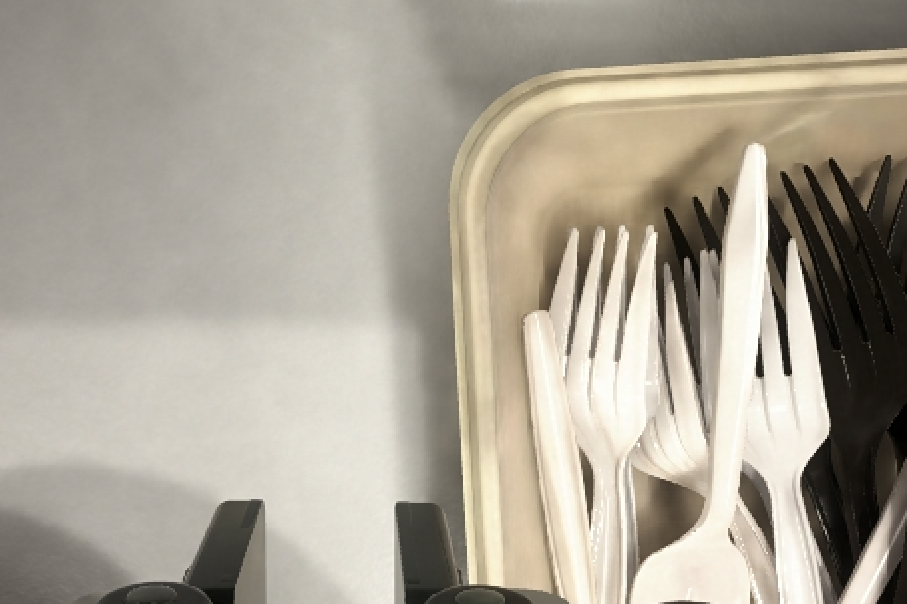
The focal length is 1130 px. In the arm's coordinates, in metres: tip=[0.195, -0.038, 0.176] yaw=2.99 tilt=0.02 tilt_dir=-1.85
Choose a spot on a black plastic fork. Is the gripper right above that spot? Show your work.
Black plastic fork: pixel (882, 390)
Going straight down, the gripper lands at: (346, 414)
Offset right in the image ≈ 0.120 m
Offset up in the image ≈ 0.011 m
Image right, in the arm's axes = (cos(yaw), sin(yaw)) = (cos(2.99), sin(2.99)) = (-0.989, 0.151)
Image up, in the arm's axes = (-sin(yaw), cos(yaw)) = (-0.151, -0.989)
Move = offset right × image right + offset up × image up = 0.120 × (-0.989, 0.151) + 0.011 × (-0.151, -0.989) = (-0.120, 0.007) m
New position = tip + move = (0.195, -0.038) + (-0.120, 0.007) = (0.075, -0.031) m
Distance to move = √((-0.120)² + 0.007²) = 0.120 m
Lined up (within 0.02 m)? 0.120 ≥ 0.02, so no
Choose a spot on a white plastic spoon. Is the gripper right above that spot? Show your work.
White plastic spoon: pixel (663, 575)
Going straight down, the gripper lands at: (346, 414)
Offset right in the image ≈ 0.078 m
Offset up in the image ≈ -0.038 m
Image right, in the arm's axes = (cos(yaw), sin(yaw)) = (cos(2.99), sin(2.99)) = (-0.989, 0.151)
Image up, in the arm's axes = (-sin(yaw), cos(yaw)) = (-0.151, -0.989)
Move = offset right × image right + offset up × image up = 0.078 × (-0.989, 0.151) + (-0.038) × (-0.151, -0.989) = (-0.071, 0.049) m
New position = tip + move = (0.195, -0.038) + (-0.071, 0.049) = (0.124, 0.011) m
Distance to move = √((-0.071)² + 0.049²) = 0.086 m
Lined up (within 0.02 m)? 0.086 ≥ 0.02, so no
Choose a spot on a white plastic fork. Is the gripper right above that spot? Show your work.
White plastic fork: pixel (677, 442)
Going straight down, the gripper lands at: (346, 414)
Offset right in the image ≈ 0.076 m
Offset up in the image ≈ -0.002 m
Image right, in the arm's axes = (cos(yaw), sin(yaw)) = (cos(2.99), sin(2.99)) = (-0.989, 0.151)
Image up, in the arm's axes = (-sin(yaw), cos(yaw)) = (-0.151, -0.989)
Move = offset right × image right + offset up × image up = 0.076 × (-0.989, 0.151) + (-0.002) × (-0.151, -0.989) = (-0.075, 0.013) m
New position = tip + move = (0.195, -0.038) + (-0.075, 0.013) = (0.120, -0.025) m
Distance to move = √((-0.075)² + 0.013²) = 0.076 m
Lined up (within 0.02 m)? 0.076 ≥ 0.02, so no
